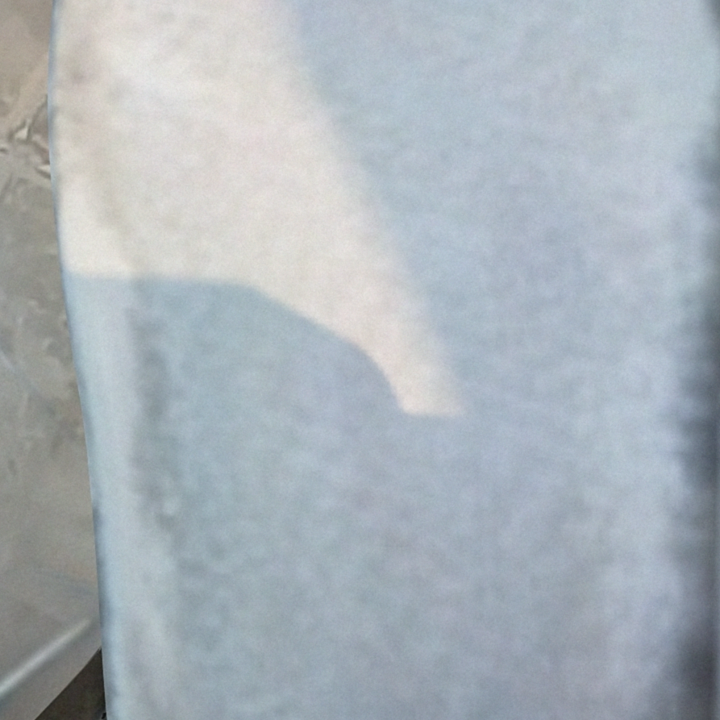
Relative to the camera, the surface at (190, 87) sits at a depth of 63 millimeters.
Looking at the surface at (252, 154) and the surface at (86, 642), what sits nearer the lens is the surface at (252, 154).
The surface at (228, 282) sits 63 millimeters from the camera.
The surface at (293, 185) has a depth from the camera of 62 millimeters.
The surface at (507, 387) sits 61 millimeters from the camera.
